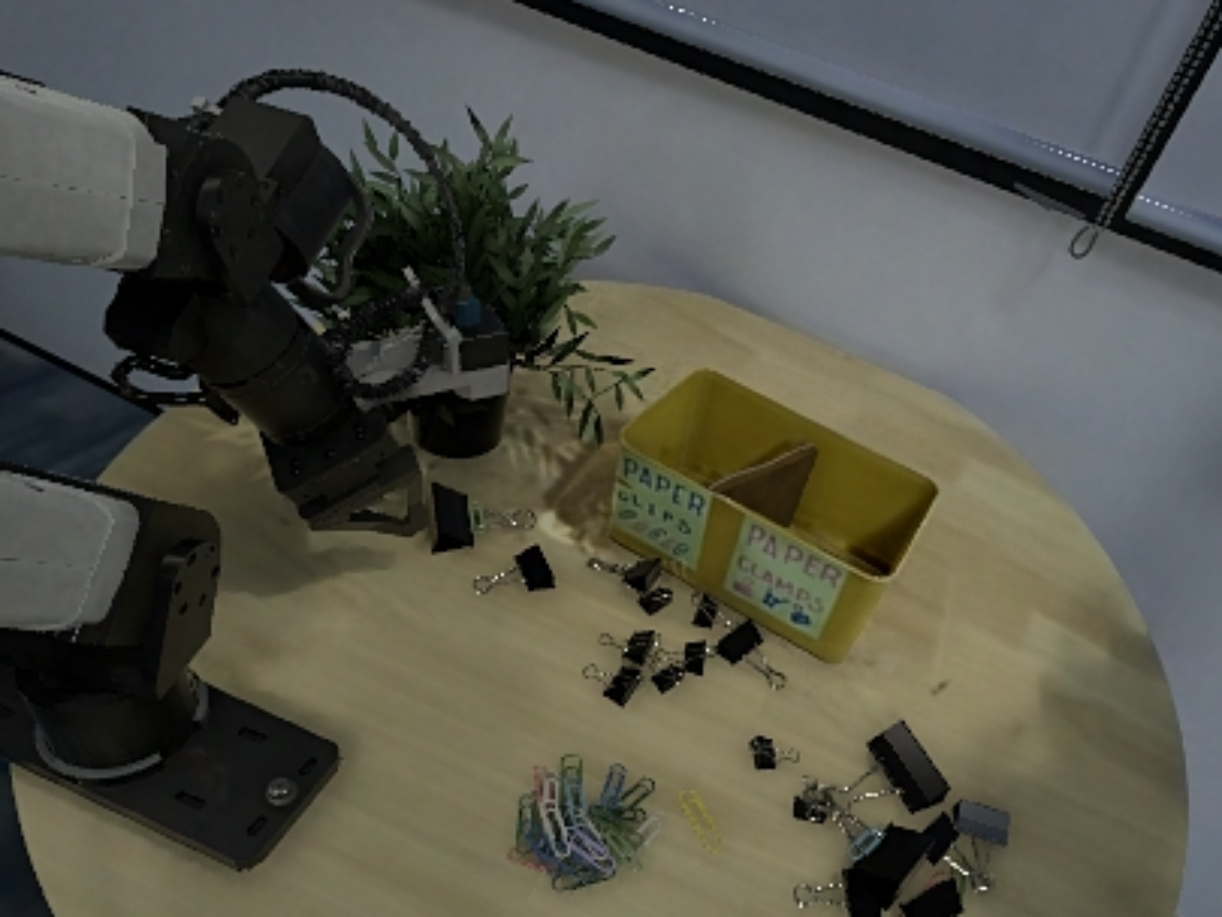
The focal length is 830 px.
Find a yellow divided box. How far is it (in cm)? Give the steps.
Position in the image: (698, 426)
Opposite edges: (706, 595), (808, 417)
Apparent size = sqrt((808 - 706)^2 + (595 - 417)^2) = 205 px
Real size: about 15.6 cm
Depth = focal length * real size / apparent size = 830 * 15.6 / 205 = 63.2 cm
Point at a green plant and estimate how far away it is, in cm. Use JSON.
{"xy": [544, 291], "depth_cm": 56.0}
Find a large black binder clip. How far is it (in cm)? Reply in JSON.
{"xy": [445, 538], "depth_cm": 58.6}
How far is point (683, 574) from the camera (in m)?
0.602
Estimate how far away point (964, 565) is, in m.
0.701
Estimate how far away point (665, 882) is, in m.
0.447
